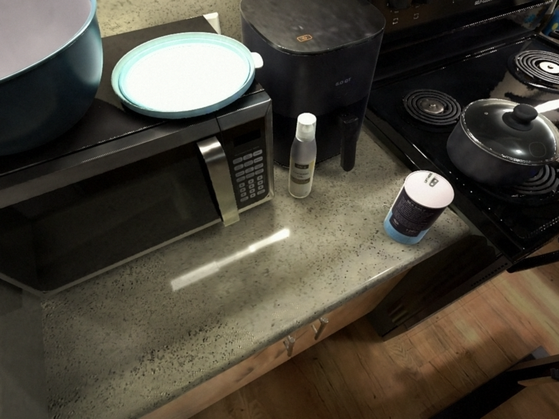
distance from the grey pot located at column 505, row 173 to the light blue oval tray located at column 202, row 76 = 23.6 inches
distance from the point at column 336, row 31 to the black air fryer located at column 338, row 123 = 6.5 inches
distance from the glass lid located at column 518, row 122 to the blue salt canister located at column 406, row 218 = 11.4 inches
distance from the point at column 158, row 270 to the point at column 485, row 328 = 58.0 inches
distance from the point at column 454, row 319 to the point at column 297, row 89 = 53.1 inches
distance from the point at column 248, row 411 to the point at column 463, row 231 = 41.9 inches
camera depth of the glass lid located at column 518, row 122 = 22.5 inches
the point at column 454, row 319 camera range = 54.1 inches
